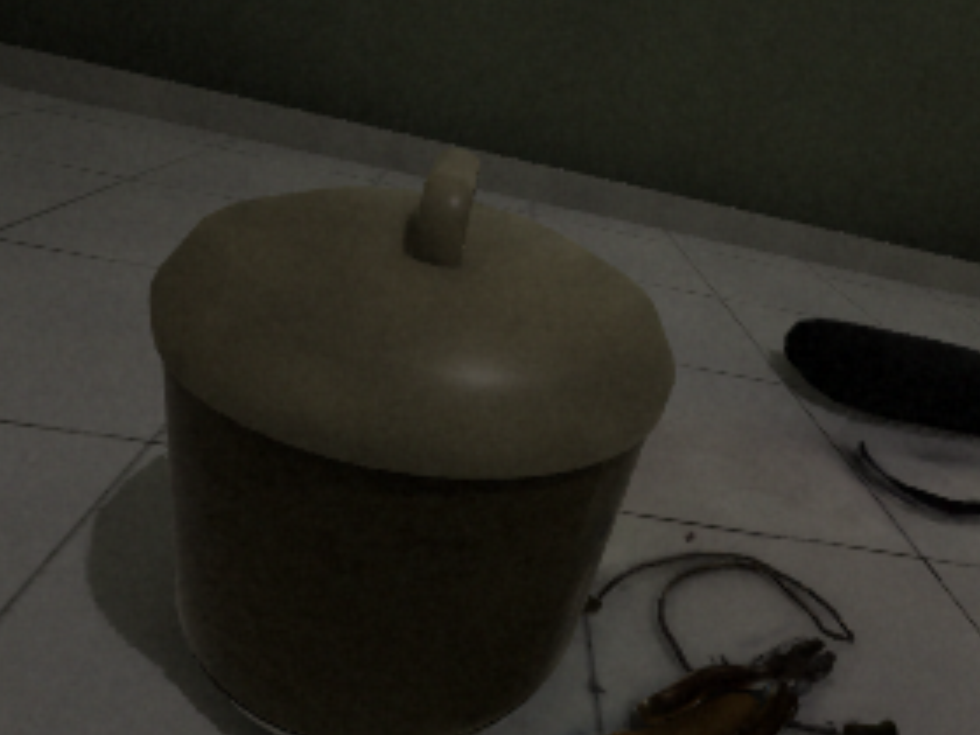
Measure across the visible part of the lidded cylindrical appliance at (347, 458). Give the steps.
Physical size ≈ 23.7 cm
Opposite edges: (168, 475), (650, 431)
Apparent size = √((650 - 168)² + (475 - 431)²) = 484 px
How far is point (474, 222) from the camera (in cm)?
36.6
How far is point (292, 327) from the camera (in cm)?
25.9
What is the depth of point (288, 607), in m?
0.31
